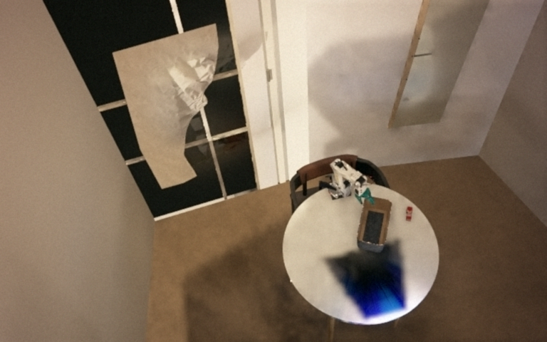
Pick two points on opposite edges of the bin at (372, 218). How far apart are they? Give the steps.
True size ≈ 26.4 cm
Edges: (368, 250), (379, 198)
Apparent size = √((379 - 368)² + (250 - 198)²) = 53 px
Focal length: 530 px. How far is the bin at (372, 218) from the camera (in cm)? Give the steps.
Distance from the camera = focal length × true size / apparent size = 530 × 26.4 / 53 = 264.0 cm
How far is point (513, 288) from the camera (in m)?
3.097
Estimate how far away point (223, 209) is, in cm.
354.0
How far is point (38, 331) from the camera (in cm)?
181.9
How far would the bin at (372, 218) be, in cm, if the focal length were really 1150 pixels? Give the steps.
Distance from the camera = focal length × true size / apparent size = 1150 × 26.4 / 53 = 572.8 cm
